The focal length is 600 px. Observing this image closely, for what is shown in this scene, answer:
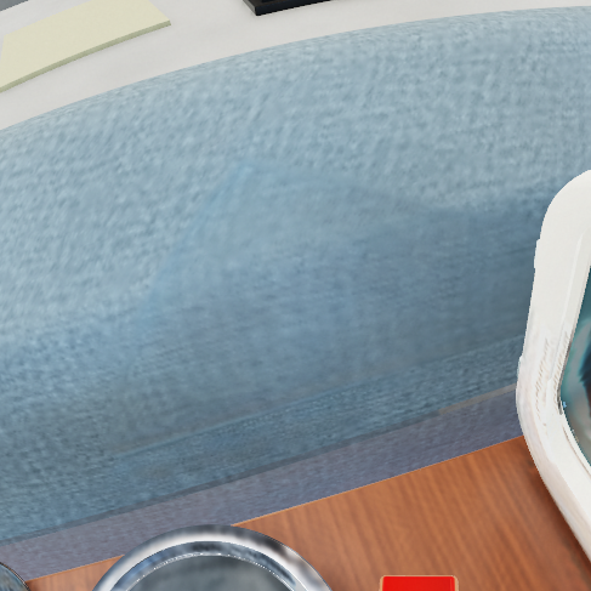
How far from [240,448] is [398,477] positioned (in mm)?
112

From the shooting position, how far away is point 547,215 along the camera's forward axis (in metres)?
0.155

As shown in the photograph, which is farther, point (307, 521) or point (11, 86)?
point (11, 86)

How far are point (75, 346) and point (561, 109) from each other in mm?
261

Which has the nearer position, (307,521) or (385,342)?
(307,521)

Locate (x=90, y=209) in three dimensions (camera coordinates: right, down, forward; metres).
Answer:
(-0.095, -0.040, 0.264)

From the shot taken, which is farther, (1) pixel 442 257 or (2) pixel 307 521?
(1) pixel 442 257

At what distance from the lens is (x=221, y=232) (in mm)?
260

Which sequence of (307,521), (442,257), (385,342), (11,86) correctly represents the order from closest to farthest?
(307,521) < (442,257) < (385,342) < (11,86)

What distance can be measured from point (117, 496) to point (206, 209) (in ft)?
0.574

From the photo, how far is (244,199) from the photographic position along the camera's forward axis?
0.864 ft

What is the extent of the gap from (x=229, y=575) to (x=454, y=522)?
0.296 ft

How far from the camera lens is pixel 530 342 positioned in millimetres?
190

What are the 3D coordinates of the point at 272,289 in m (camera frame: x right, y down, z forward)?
(-0.010, -0.003, 0.267)

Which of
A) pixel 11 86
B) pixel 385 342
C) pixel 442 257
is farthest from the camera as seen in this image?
pixel 11 86

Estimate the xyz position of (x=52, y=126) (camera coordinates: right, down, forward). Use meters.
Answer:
(-0.124, -0.084, 0.278)

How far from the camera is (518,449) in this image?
23.4cm

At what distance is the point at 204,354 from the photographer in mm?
278

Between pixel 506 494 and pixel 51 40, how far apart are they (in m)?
0.741

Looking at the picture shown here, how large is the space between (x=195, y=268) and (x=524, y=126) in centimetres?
17.0

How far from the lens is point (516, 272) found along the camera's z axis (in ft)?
0.949

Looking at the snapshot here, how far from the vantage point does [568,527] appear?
20.4 centimetres

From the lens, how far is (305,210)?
0.262m
